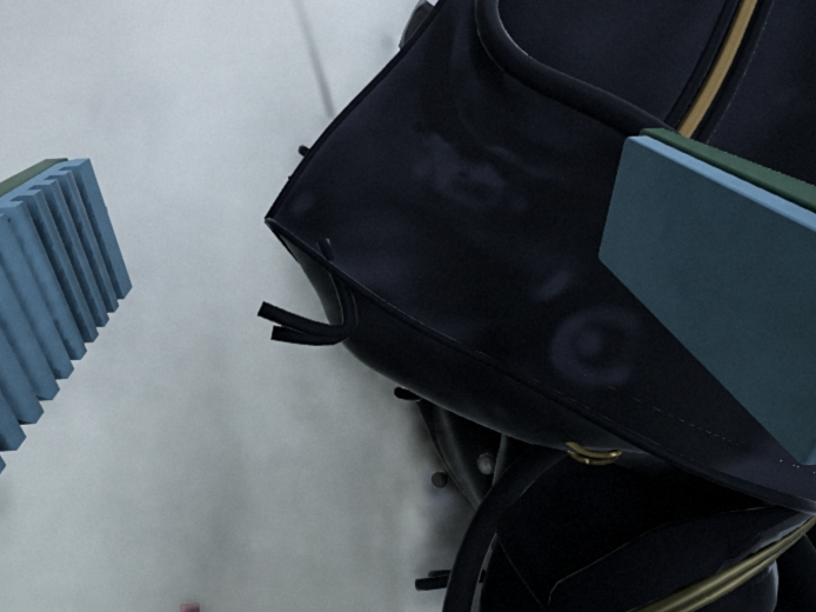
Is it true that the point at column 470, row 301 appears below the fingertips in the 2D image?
Yes.
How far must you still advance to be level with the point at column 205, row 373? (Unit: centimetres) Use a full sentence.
Counting only the direction the gripper points, the point at column 205, row 373 is ahead of the jaw tips by 14.0 cm.
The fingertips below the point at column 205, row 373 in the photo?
No.
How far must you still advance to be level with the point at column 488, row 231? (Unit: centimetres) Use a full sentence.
Counting only the direction the gripper points, the point at column 488, row 231 is ahead of the jaw tips by 8.9 cm.
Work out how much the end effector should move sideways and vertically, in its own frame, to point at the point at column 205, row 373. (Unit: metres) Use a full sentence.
To line the gripper up with the point at column 205, row 373 in its own frame, it should move 0.087 m to the left and 0.159 m down.
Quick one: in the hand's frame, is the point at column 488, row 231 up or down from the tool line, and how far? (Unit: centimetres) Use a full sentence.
The up/down move of the end effector in its own frame that lines it up with the point at column 488, row 231 is 4.7 cm down.
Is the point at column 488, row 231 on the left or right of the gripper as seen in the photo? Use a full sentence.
To line up with the point at column 488, row 231, the gripper must shift right.
